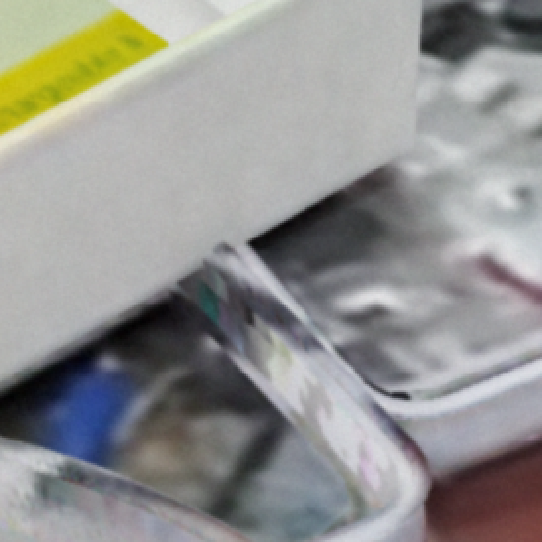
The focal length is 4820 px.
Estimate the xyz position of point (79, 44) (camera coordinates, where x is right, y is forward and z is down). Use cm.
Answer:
(-2.8, 70.9, -3.3)

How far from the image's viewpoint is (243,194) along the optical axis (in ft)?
2.229

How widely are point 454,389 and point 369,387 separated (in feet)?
0.053

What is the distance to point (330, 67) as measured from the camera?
0.678 meters

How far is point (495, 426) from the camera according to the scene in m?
0.659

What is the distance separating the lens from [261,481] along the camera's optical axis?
0.658 m

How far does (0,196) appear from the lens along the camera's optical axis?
64.6 cm

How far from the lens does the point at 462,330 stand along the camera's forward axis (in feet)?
2.209

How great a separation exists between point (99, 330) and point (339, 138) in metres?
0.044

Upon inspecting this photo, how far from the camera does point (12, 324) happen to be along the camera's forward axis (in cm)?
66.1

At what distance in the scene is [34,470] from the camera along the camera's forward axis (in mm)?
534

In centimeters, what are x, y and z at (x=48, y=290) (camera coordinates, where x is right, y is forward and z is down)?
(-3.1, 66.3, 0.3)

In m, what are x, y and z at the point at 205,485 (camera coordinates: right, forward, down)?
(-0.009, 0.658, 0.029)

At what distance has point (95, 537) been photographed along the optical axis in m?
0.536
